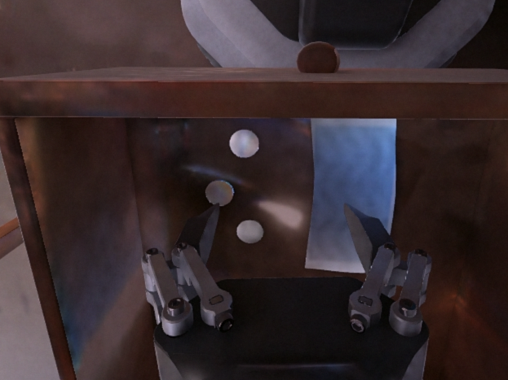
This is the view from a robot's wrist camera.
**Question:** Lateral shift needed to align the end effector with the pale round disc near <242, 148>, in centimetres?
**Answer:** Left 3.2 cm

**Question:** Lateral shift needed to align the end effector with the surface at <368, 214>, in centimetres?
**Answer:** Right 7.9 cm

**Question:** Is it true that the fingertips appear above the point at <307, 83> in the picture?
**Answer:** No

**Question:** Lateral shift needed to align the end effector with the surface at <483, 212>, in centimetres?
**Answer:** Right 17.9 cm

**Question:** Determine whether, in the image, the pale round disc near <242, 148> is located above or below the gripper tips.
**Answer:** Above

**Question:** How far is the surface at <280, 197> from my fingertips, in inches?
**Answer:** 2.4 in

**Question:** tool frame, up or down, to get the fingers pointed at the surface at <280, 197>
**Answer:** Down

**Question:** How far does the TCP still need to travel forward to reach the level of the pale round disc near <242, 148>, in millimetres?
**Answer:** 54 mm

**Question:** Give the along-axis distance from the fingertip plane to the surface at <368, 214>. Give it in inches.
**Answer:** 1.9 in

